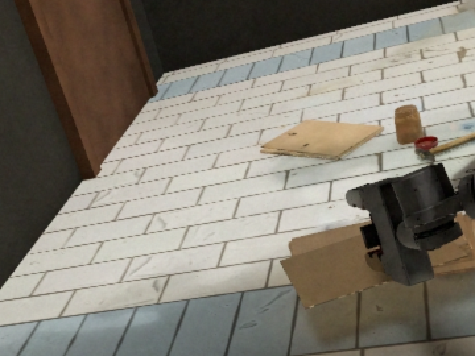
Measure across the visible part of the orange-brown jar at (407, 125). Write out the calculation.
Actual span ≈ 11.3 cm
Endpoints: (404, 105), (411, 143)
Apparent span = sqrt((411 - 404)^2 + (143 - 105)^2) = 39 px
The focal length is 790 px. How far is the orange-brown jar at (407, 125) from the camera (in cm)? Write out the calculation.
Depth = focal length * actual span / apparent span = 790 * 11.3 / 39 = 228.9 cm
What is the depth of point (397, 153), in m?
2.203
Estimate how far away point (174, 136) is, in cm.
293.6
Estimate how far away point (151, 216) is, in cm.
233.6
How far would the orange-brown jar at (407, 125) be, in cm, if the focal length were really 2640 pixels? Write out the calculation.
Depth = focal length * actual span / apparent span = 2640 * 11.3 / 39 = 764.9 cm
